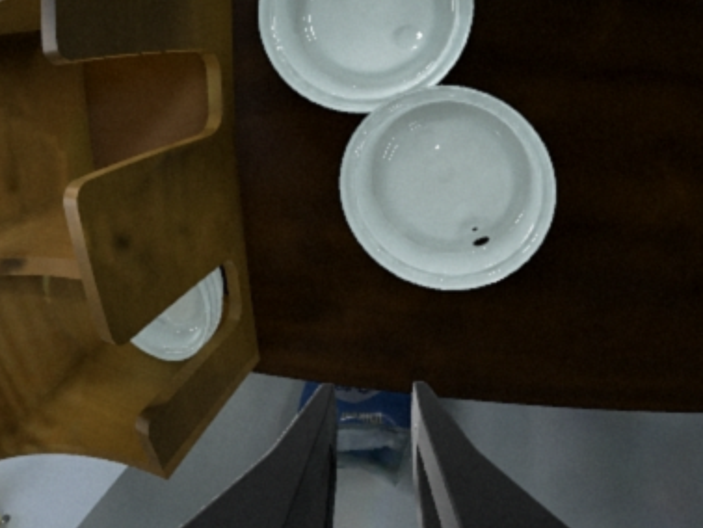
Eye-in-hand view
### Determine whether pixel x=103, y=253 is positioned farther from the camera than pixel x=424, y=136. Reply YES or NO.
NO.

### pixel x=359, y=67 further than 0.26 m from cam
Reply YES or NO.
NO.

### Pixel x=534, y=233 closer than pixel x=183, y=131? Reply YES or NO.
YES.

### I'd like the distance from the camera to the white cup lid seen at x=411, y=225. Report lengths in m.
It's about 0.21 m away.

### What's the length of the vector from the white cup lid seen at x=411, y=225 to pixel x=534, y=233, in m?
Close to 0.06 m.

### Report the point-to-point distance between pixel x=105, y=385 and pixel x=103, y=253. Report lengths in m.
Straight line: 0.14 m.

